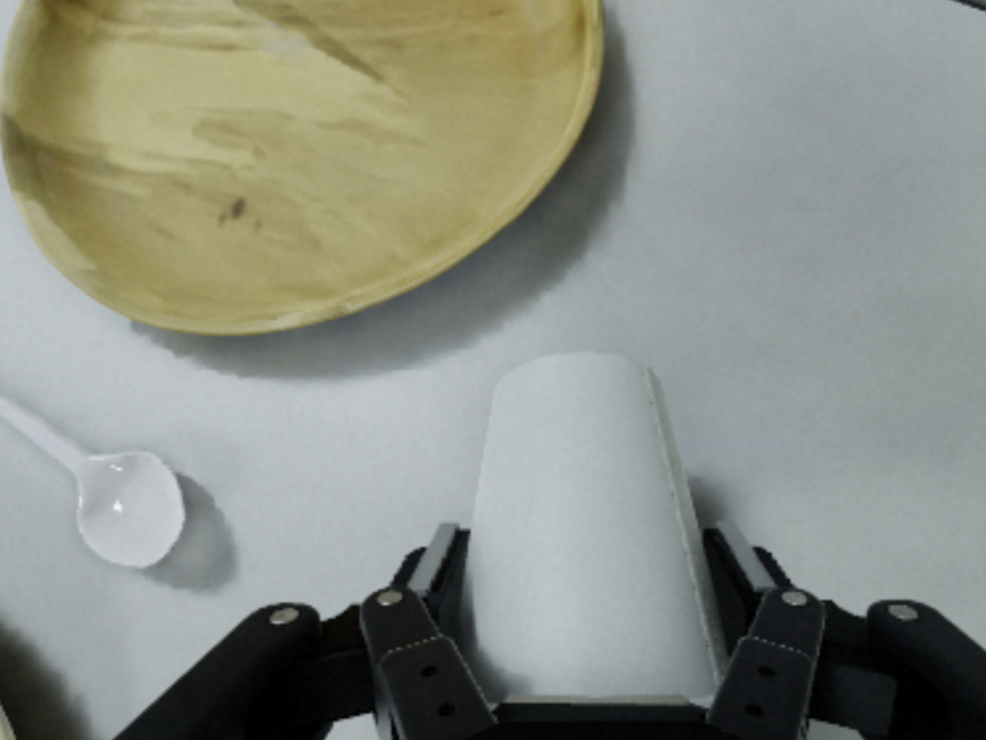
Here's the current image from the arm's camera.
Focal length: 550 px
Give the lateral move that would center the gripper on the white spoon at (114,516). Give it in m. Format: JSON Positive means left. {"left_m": 0.177}
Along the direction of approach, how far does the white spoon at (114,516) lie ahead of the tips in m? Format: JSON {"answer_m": 0.044}
